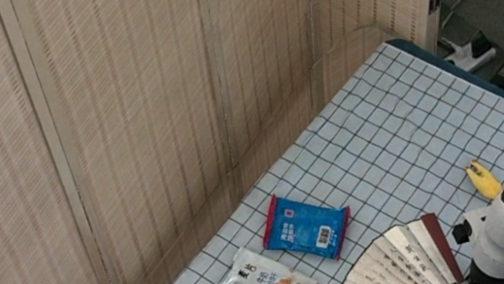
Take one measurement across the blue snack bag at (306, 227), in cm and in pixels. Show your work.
Actual size ≈ 16.5 cm
Edges: (267, 221), (345, 233)
Size in pixels = sqrt((345 - 267)^2 + (233 - 221)^2) = 79 px
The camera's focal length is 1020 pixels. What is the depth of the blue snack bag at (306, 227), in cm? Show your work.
Depth = focal length * actual size / size in pixels = 1020 * 16.5 / 79 = 213.0 cm
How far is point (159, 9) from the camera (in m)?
1.858
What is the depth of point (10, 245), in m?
1.645
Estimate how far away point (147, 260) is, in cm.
219.0
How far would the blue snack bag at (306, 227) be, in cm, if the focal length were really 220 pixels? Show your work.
Depth = focal length * actual size / size in pixels = 220 * 16.5 / 79 = 45.9 cm
